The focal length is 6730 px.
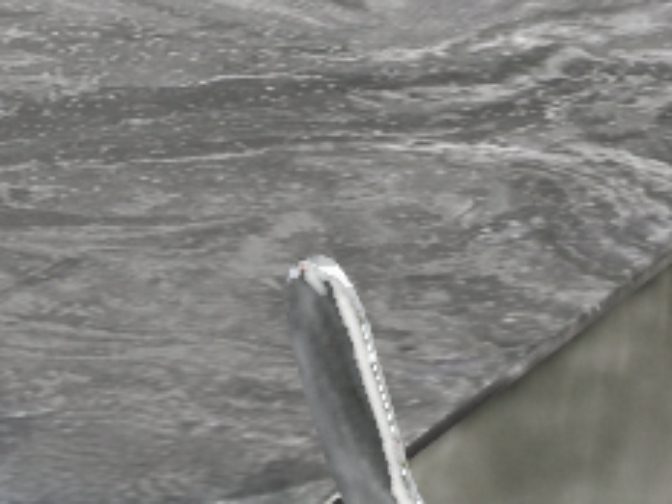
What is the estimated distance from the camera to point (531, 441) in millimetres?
1485

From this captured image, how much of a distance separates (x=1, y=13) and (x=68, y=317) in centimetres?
21.4

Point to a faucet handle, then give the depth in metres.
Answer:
[325,340], 1.237 metres

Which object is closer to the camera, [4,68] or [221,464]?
[221,464]

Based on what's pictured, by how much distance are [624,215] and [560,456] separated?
0.082 metres

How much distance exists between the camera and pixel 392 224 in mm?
1561

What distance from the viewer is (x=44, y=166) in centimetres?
161.2

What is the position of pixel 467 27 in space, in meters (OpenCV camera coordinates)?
(0.033, -0.056, 1.685)

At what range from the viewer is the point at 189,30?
169.7cm

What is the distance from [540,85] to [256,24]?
91 mm

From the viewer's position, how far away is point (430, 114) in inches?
64.10

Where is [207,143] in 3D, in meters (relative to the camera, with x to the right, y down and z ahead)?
(-0.031, -0.026, 1.619)

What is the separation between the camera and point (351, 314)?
122.9 centimetres

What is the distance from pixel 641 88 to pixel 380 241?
11.2 cm

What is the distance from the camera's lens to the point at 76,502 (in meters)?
1.421

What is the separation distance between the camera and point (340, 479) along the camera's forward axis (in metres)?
1.246
